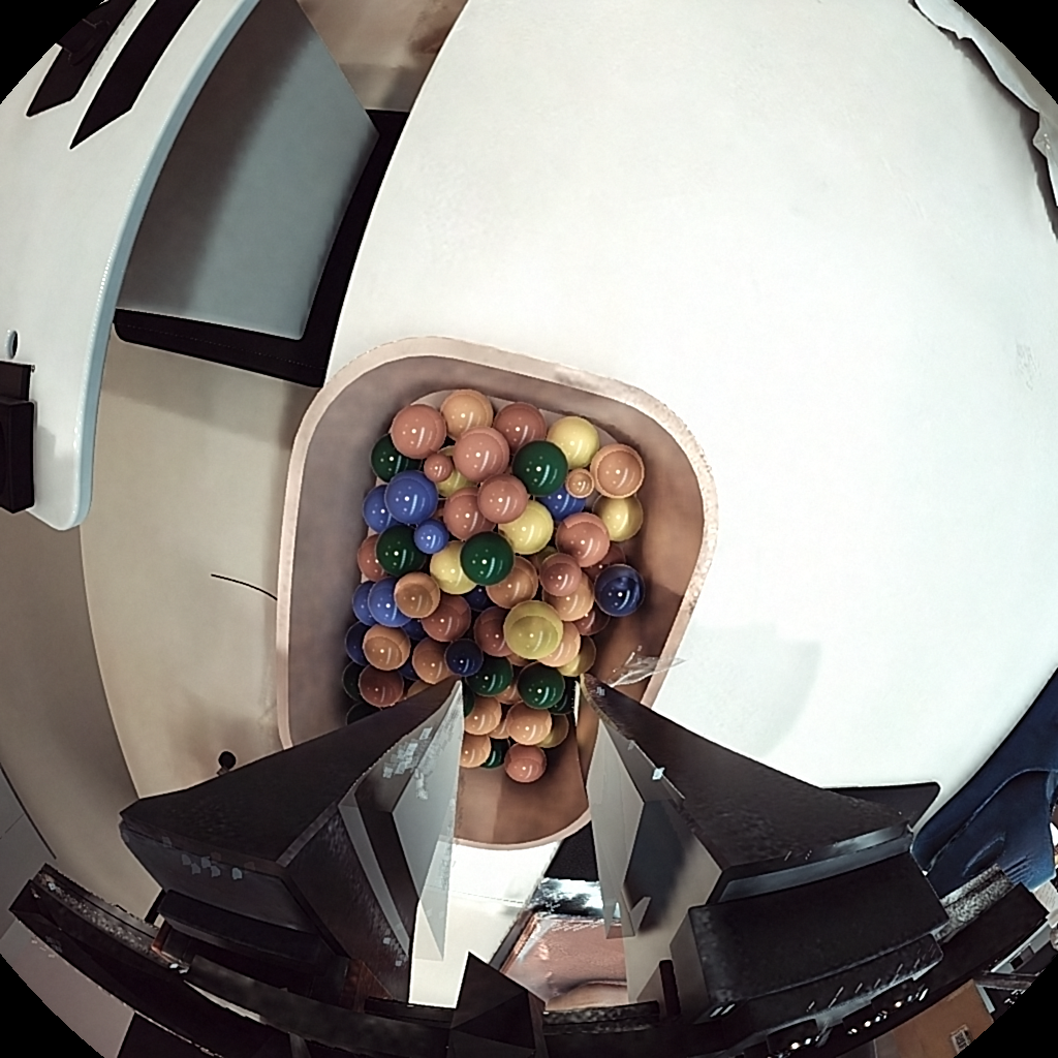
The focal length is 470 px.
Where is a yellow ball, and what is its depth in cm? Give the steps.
Pixel: (528, 628)
Edge pixels: (503, 629), (563, 629)
Apparent span = 563 − 503 = 60 px
Actual span ≈ 1.8 cm
Depth = focal length × actual span / apparent span = 470 × 1.8 / 60 = 14.1 cm
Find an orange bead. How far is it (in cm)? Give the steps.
Pixel: (411, 602)
Edge pixels: (393, 594), (439, 594)
Apparent span = 439 − 393 = 46 px
Actual span ≈ 1.4 cm
Depth = focal length × actual span / apparent span = 470 × 1.4 / 46 = 14.3 cm
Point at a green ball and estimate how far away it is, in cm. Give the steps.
Pixel: (537, 677)
Edge pixels: (517, 678), (562, 693)
Apparent span = √((562 − 517)² + (693 − 678)²) = 47 px
Actual span ≈ 1.7 cm
Depth = focal length × actual span / apparent span = 470 × 1.7 / 47 = 17.0 cm
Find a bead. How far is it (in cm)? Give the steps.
Pixel: (507, 504)
Edge pixels: (477, 498), (527, 498)
Apparent span = 527 − 477 = 50 px
Actual span ≈ 1.4 cm
Depth = focal length × actual span / apparent span = 470 × 1.4 / 50 = 13.2 cm
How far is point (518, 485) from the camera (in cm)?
13.0
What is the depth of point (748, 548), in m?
0.17
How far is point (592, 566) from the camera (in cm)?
15.3
